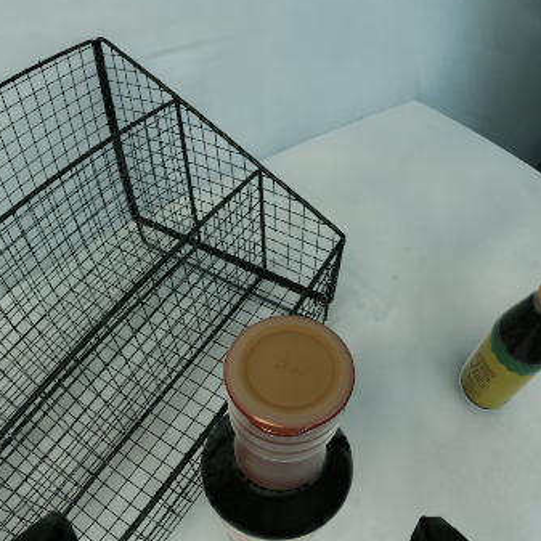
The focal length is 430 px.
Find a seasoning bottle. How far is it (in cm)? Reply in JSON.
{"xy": [268, 474], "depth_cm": 12.6}
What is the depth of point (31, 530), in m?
0.068
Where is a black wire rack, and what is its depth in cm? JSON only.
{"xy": [108, 100], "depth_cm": 33.4}
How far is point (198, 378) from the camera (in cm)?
36.9
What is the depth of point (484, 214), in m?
0.511
